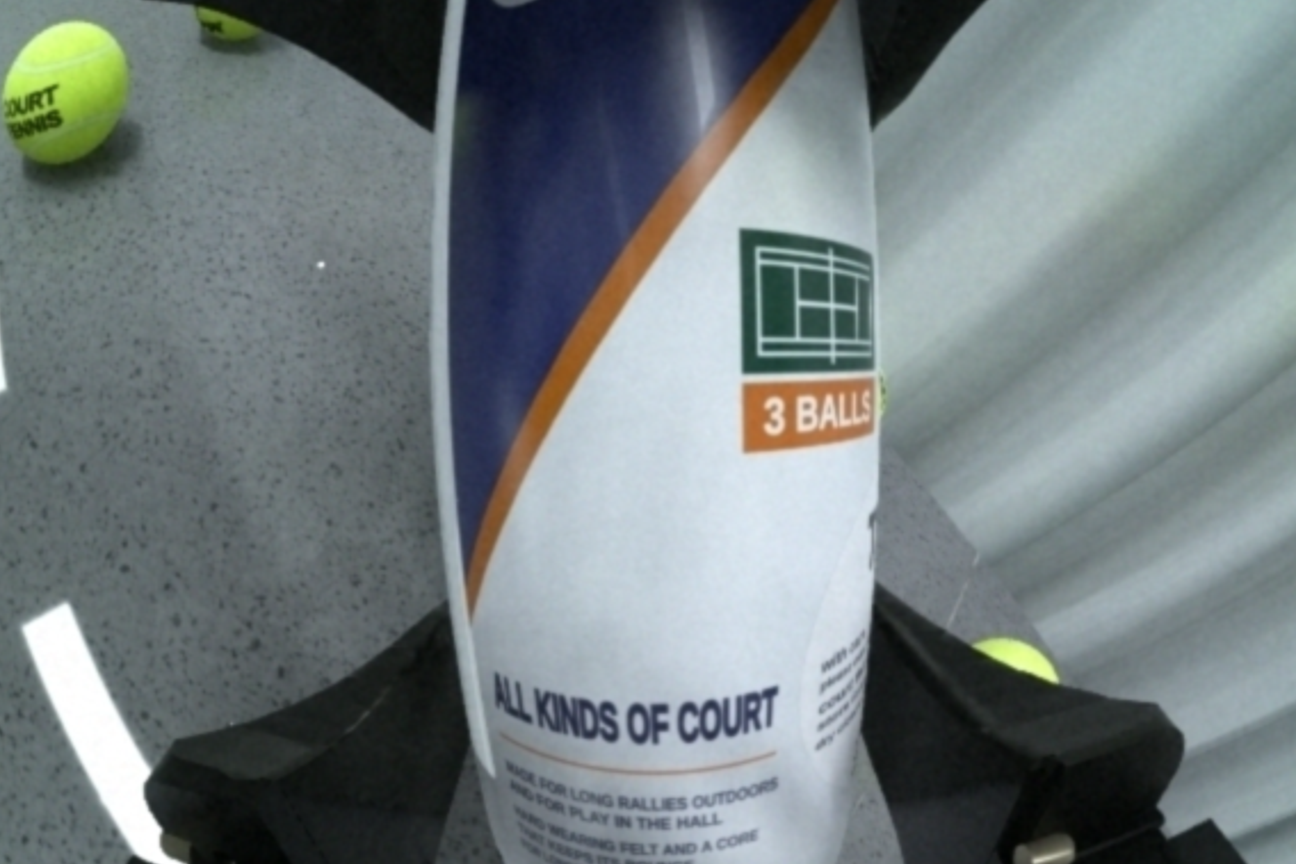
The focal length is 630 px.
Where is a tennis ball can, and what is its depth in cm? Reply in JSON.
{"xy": [729, 110], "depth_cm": 6.7}
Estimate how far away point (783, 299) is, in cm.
7.2
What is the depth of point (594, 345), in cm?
6.8
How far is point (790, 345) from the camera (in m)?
0.073
